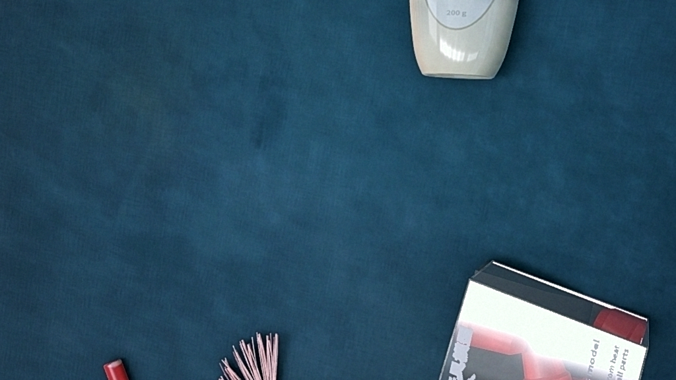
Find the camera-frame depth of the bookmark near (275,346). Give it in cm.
59.4
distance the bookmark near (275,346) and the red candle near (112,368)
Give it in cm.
14.7
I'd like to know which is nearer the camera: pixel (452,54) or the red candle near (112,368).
pixel (452,54)
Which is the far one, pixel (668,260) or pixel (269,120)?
pixel (269,120)
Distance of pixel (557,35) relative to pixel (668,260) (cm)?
15.9
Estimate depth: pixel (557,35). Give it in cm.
52.0
